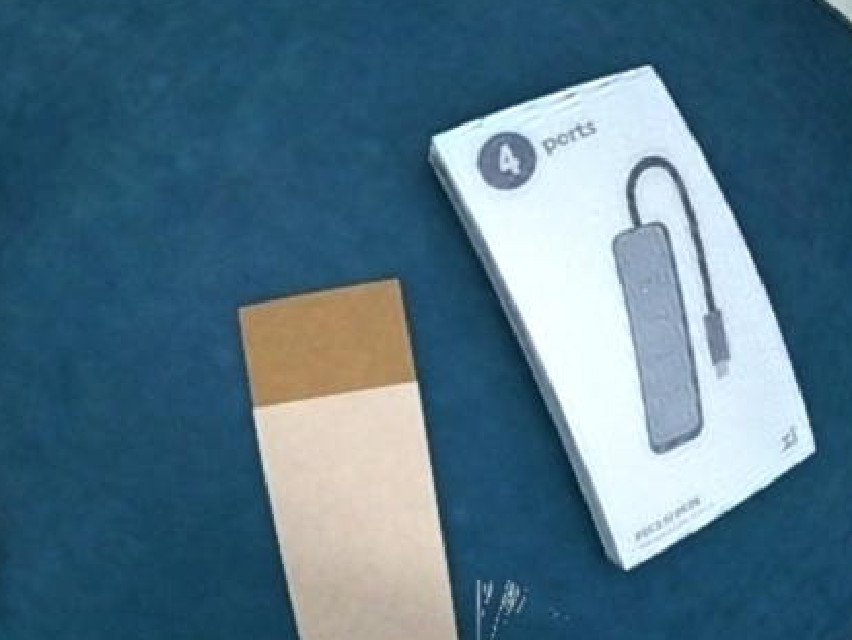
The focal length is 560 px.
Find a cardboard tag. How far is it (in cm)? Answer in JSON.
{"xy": [365, 556], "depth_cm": 22.9}
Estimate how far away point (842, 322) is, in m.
0.223
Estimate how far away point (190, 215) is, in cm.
22.6
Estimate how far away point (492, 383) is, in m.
0.227
